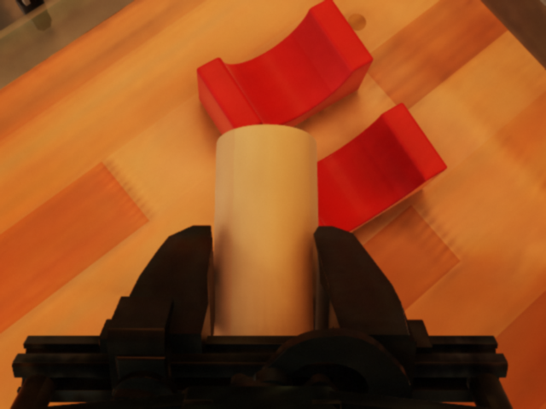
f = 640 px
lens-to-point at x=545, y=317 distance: 25.1 cm.
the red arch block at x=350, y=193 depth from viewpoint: 24.4 cm.
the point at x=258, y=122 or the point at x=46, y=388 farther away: The point at x=258, y=122.
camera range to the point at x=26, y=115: 25.2 cm.
